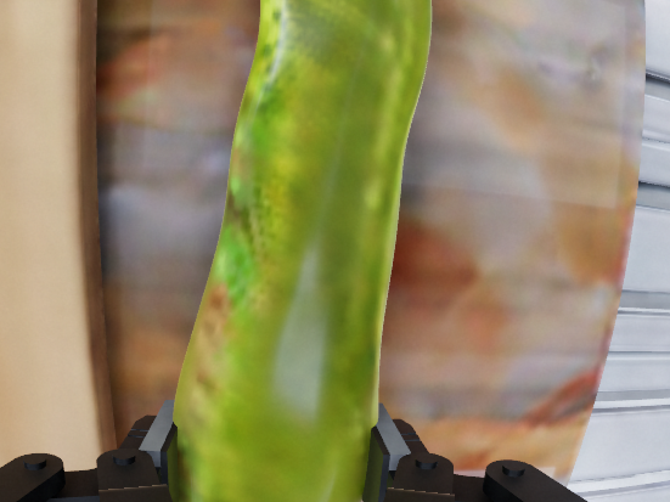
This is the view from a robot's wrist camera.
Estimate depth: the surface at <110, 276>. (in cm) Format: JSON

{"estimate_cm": 16.0}

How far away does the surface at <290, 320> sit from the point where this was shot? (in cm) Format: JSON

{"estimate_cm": 12.1}

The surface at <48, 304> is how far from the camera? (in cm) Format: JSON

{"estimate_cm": 14.0}

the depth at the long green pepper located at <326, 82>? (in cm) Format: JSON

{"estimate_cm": 11.6}

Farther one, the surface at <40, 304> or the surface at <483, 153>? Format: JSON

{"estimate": "surface at <483, 153>"}

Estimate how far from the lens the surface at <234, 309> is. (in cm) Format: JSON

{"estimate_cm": 12.1}

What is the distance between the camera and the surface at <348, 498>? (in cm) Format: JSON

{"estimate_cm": 12.9}

